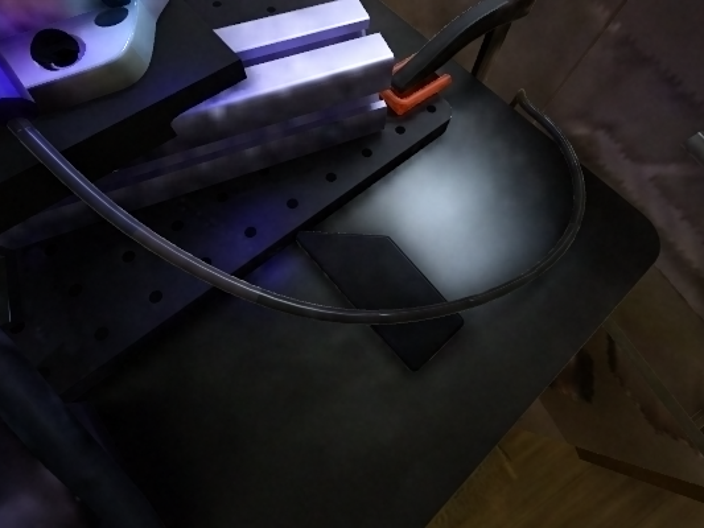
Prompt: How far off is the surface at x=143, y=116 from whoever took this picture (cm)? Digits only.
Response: 11.6

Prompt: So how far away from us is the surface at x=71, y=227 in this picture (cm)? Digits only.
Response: 15.3

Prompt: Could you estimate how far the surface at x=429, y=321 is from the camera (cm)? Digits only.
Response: 14.6

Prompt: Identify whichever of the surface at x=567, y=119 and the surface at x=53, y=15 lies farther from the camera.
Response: surface at x=567, y=119

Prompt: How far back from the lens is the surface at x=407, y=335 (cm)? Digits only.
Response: 14.5

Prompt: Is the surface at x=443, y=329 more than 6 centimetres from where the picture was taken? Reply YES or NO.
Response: YES.

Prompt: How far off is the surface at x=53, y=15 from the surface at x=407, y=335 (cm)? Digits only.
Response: 17.8

